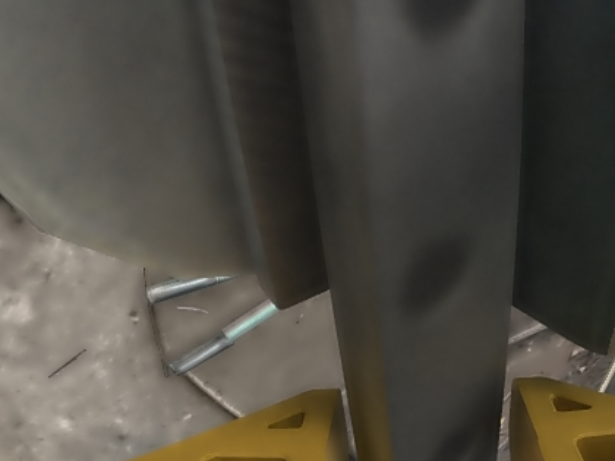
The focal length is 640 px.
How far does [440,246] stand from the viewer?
6.2 cm

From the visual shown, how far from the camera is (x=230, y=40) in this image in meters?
0.064

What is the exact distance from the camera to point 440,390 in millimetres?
74

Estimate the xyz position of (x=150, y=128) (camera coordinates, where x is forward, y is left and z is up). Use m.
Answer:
(0.070, 0.018, 0.011)

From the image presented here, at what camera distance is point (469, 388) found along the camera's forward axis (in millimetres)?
79

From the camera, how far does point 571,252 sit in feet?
0.227

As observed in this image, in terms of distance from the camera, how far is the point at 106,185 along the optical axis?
7.0 cm

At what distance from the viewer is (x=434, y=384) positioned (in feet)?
0.240

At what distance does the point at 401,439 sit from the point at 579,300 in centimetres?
2.7

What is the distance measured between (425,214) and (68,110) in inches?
1.52

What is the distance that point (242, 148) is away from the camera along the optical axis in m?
0.071

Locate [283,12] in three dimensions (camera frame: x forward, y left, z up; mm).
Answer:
(65, 3, 23)
